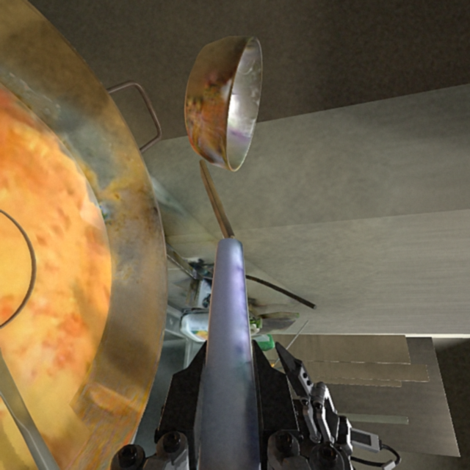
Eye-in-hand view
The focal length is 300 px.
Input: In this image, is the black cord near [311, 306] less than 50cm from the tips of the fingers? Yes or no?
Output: yes
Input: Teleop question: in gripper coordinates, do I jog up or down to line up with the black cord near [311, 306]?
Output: down
